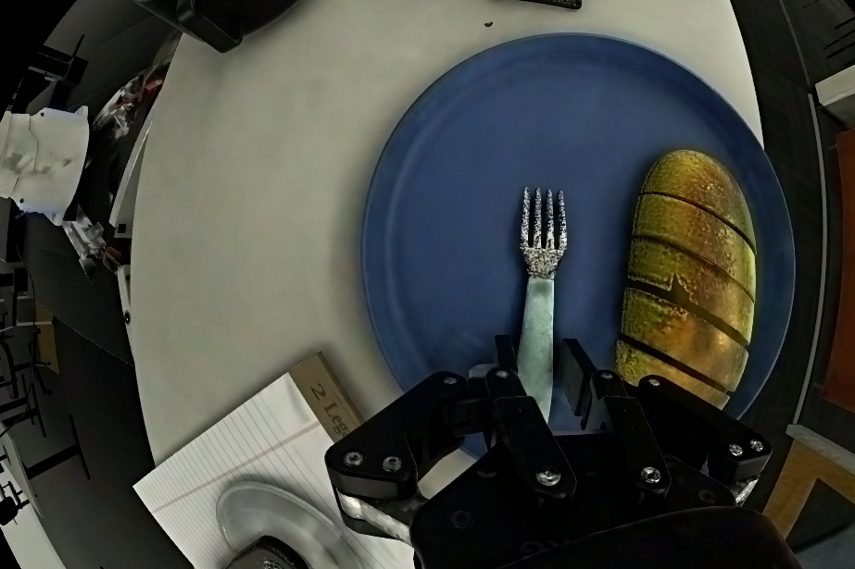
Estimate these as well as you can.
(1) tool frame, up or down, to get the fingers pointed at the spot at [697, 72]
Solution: Up
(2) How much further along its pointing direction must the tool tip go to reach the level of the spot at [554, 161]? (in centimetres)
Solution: 2.4 centimetres
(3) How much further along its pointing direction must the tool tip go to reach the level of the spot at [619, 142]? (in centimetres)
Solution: 2.7 centimetres
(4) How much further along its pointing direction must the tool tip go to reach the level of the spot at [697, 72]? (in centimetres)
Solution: 4.5 centimetres
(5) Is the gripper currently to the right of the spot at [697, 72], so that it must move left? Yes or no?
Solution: No
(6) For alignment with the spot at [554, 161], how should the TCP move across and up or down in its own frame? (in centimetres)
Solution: Right by 0.9 centimetres, up by 9.6 centimetres
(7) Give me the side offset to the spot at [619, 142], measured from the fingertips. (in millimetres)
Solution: Right by 46 millimetres
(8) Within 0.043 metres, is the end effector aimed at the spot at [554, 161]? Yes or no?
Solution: No
